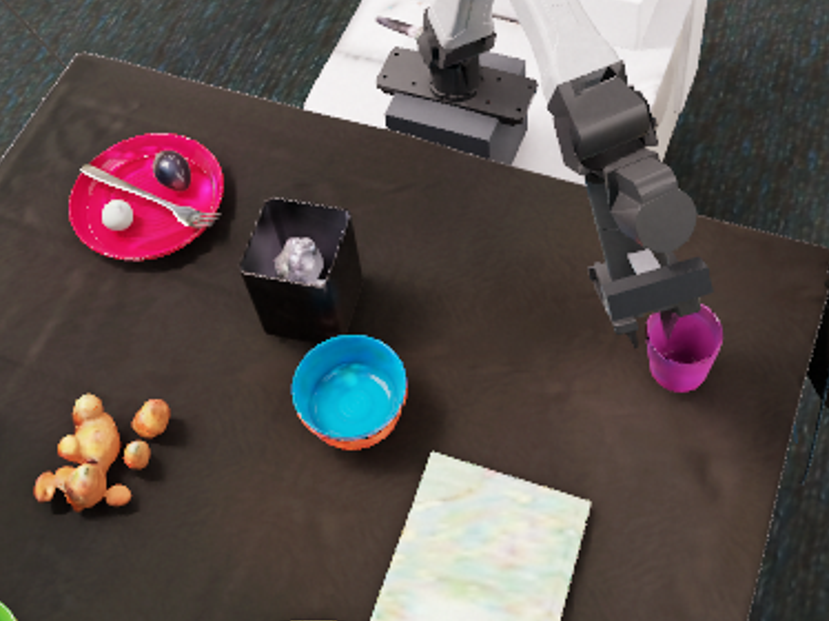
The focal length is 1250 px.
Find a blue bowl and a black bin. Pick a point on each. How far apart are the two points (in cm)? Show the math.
Blue bowl: pixel (344, 402), depth: about 131.1 cm
Black bin: pixel (289, 298), depth: about 129.6 cm
Offset across the image: about 12.4 cm
Depth offset = 131.1 - 129.6 = 1.5 cm
Total distance = sqrt(offset across the image^2 + depth offset^2) = sqrt(12.4^2 + 1.5^2) = 12.5 cm
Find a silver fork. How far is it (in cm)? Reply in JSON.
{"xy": [185, 214], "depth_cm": 147.0}
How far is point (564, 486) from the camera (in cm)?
125.2
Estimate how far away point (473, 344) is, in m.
1.357
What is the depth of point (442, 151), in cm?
151.9
